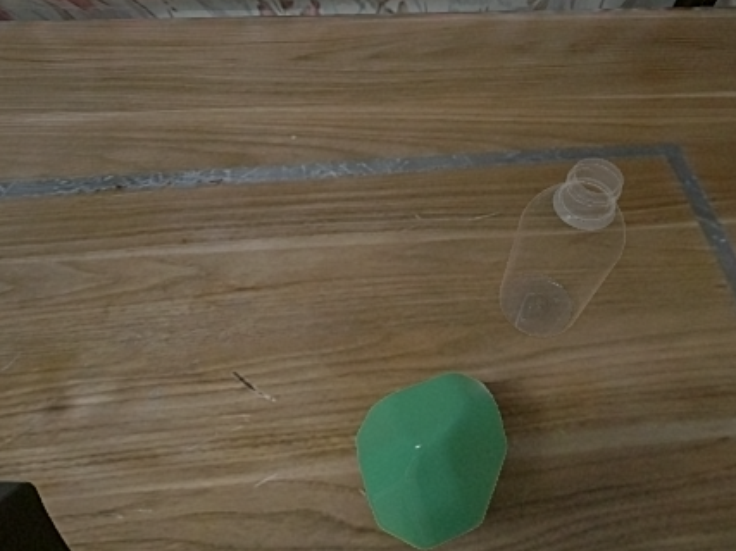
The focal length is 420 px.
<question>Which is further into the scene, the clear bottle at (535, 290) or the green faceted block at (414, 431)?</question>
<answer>The clear bottle</answer>
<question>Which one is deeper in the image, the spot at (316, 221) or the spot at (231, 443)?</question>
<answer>The spot at (316, 221)</answer>
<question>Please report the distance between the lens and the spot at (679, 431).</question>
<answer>About 244 millimetres</answer>
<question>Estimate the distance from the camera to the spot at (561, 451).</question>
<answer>About 251 millimetres</answer>
